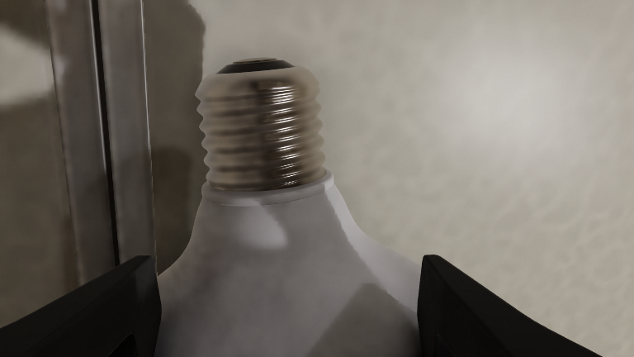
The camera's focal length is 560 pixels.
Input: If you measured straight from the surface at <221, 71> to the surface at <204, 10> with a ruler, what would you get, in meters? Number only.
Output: 0.035
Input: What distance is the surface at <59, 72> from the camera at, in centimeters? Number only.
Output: 13.5
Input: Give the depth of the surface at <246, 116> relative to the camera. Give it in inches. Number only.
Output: 4.2
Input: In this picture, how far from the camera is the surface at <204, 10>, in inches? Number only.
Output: 5.5
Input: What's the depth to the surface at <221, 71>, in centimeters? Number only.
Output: 11.3
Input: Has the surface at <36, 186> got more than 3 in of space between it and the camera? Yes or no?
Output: yes
